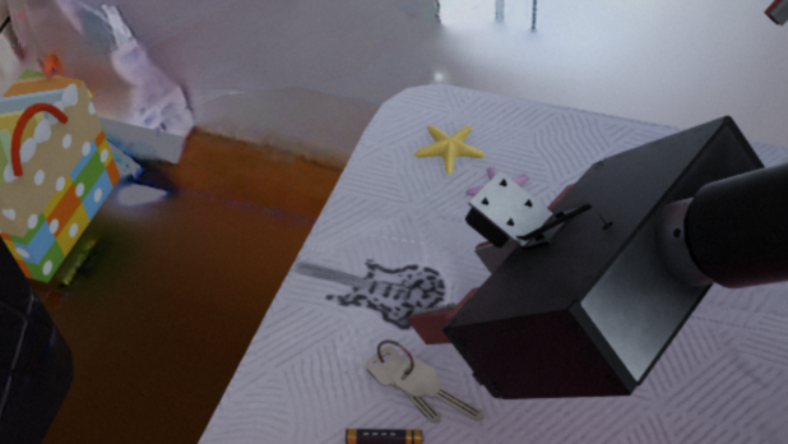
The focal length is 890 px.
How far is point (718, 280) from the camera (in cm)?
34.8
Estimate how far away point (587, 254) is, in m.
0.38
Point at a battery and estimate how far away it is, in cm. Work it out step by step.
Location: (378, 439)
Endpoints: (345, 438), (424, 438)
Span in the image = 424 - 345 = 79 px
Real span ≈ 4.4 cm
Distance = focal length * real span / span in the image = 890 * 4.4 / 79 = 49.6 cm
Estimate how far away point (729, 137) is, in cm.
40.4
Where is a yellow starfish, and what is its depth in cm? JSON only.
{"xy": [441, 147], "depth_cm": 65.1}
